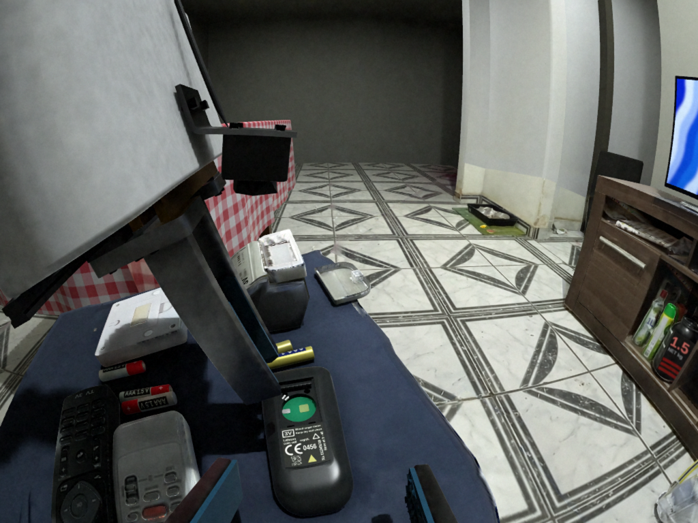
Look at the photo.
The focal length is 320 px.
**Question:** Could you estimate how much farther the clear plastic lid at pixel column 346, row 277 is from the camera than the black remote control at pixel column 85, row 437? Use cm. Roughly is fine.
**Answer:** 19 cm

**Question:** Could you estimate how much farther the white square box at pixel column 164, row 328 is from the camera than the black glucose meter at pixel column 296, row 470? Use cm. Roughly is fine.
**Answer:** 9 cm

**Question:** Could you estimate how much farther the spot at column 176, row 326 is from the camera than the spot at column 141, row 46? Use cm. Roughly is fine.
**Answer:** 16 cm

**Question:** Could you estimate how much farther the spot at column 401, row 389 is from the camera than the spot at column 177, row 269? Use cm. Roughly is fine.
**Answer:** 10 cm

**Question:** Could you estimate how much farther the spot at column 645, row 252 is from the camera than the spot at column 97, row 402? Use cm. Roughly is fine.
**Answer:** 66 cm

